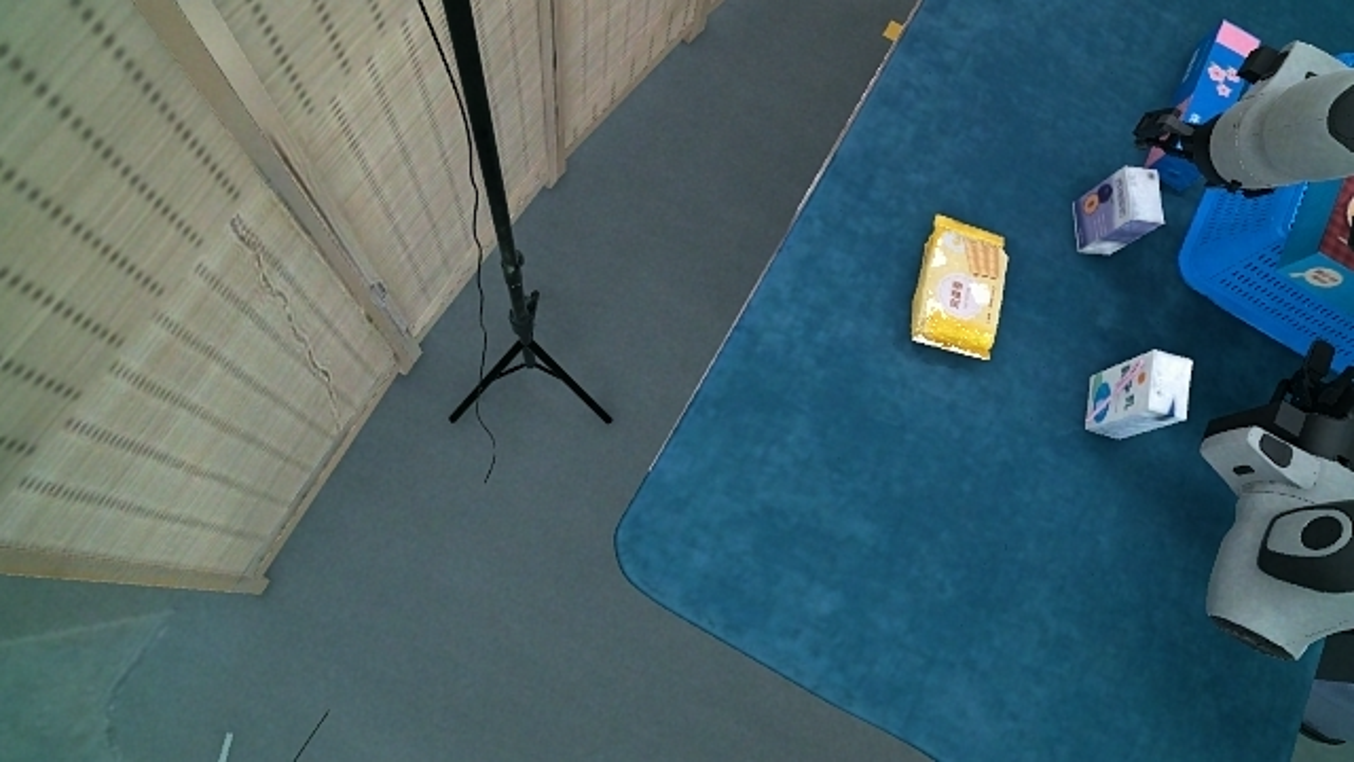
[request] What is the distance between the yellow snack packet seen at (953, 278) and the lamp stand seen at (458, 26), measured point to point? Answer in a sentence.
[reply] The estimated distance from the lamp stand seen at (458, 26) to the yellow snack packet seen at (953, 278) is 0.562m.
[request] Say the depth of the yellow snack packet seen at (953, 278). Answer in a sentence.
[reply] The range from the camera to the yellow snack packet seen at (953, 278) is 0.892m.
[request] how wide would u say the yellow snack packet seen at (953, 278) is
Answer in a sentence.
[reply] In reality, the yellow snack packet seen at (953, 278) is 0.091m wide.
